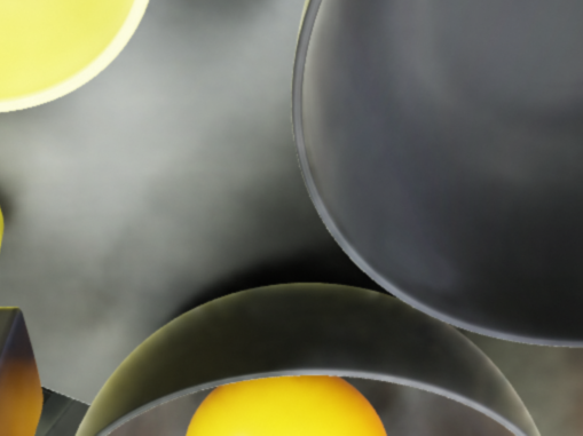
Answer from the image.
forward reach from the jaw tips to the surface at <310, 223> = 130 mm.
the surface at <87, 39> L/R of the jaws = Left.
end effector to the surface at <87, 39> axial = 59 mm.
